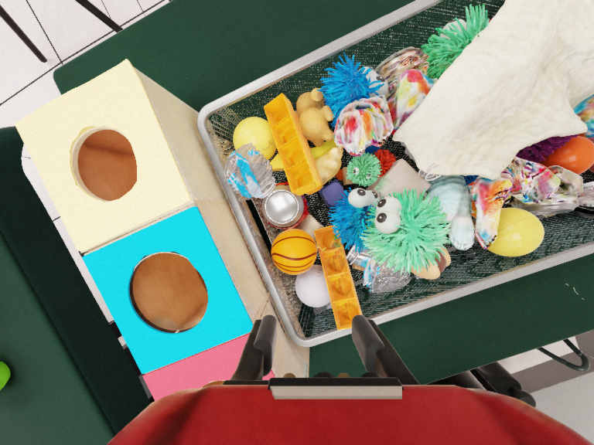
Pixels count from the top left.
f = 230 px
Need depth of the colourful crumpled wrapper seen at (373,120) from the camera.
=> The depth is 0.242 meters.
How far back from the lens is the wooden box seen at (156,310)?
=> 0.266 meters.
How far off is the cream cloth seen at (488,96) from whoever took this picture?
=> The camera is 0.224 meters from the cream cloth seen at (488,96).
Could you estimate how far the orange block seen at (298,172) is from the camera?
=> The camera is 0.285 meters from the orange block seen at (298,172).
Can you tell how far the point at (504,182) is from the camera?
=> The point at (504,182) sits about 0.226 meters away.
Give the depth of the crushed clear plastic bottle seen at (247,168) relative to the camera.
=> 0.268 meters from the camera.
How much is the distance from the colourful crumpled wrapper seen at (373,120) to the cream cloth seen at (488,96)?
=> Somewhere around 0.110 meters.
